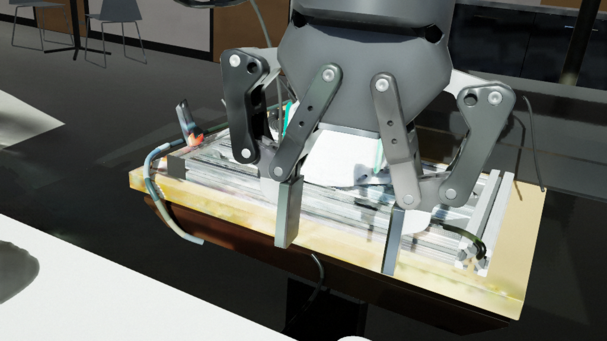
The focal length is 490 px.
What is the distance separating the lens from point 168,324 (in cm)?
49.0

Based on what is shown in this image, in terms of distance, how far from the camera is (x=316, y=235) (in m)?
0.674

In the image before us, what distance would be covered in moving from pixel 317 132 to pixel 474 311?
0.441 metres

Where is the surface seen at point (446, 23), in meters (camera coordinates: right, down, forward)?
(0.062, -0.064, 0.214)

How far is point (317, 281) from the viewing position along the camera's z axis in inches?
27.56

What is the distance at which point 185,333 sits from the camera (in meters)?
0.482

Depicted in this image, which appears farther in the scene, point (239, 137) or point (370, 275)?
point (370, 275)

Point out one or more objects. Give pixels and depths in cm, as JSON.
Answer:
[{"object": "cord", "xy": [302, 311], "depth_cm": 71.0}]

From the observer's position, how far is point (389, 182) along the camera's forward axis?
2.319 ft

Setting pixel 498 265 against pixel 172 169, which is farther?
pixel 172 169

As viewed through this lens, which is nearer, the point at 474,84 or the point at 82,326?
the point at 474,84

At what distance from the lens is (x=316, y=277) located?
0.698 meters

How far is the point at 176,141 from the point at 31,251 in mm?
373

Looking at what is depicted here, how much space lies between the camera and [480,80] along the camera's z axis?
22.0 cm

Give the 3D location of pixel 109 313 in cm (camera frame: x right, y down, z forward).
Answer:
(-19.5, 14.4, 49.8)

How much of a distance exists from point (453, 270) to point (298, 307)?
1.095 feet

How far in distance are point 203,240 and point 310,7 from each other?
64.4 centimetres

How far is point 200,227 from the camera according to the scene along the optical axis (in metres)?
0.781
